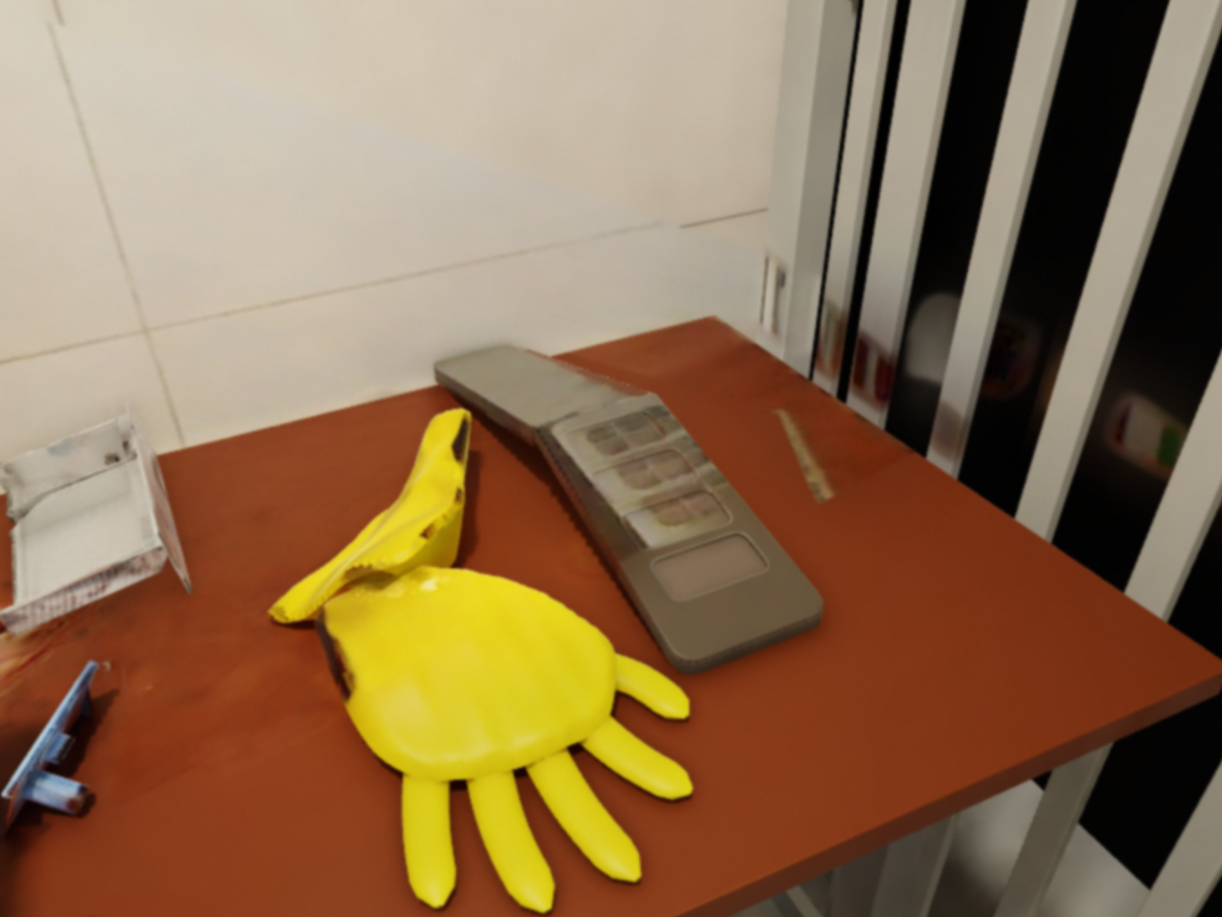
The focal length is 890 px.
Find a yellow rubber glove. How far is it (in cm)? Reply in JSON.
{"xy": [450, 687], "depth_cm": 47.8}
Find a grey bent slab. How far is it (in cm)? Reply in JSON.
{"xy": [602, 436], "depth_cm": 62.5}
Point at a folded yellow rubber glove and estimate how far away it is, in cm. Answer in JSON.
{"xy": [439, 468], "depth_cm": 60.9}
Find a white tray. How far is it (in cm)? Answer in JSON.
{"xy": [101, 496], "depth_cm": 65.1}
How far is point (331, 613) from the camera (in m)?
0.524
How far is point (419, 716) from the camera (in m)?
0.468
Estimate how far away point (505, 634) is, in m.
0.503
